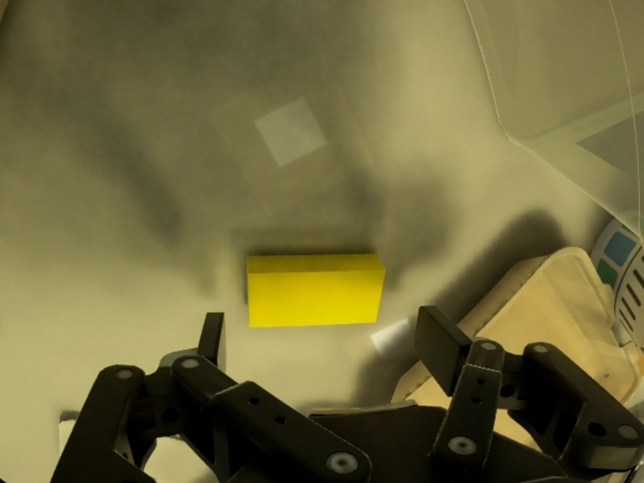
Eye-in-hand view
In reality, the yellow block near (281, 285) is 3.2 centimetres wide.
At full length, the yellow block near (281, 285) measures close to 5.9 centimetres.
